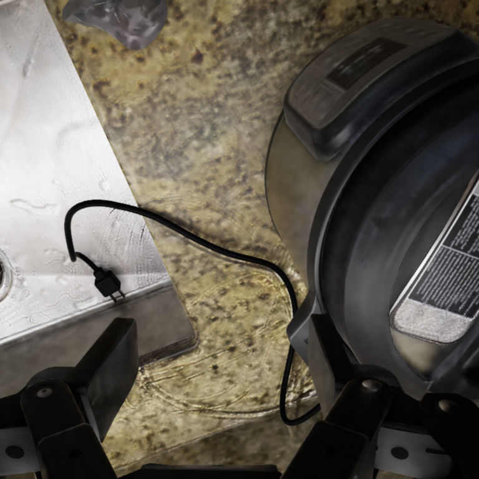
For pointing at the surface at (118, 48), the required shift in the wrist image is up.
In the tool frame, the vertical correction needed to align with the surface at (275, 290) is 16.3 cm down.
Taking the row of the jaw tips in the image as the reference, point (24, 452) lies below it.
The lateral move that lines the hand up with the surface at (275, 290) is 4.4 cm right.
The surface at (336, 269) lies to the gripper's right.
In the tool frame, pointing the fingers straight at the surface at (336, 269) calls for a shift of 6.2 cm right and 3.3 cm down.
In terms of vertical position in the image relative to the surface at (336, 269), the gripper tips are further down.
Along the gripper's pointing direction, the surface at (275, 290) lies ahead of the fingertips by 34.0 cm.
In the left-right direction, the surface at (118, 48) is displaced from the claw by 9.2 cm left.
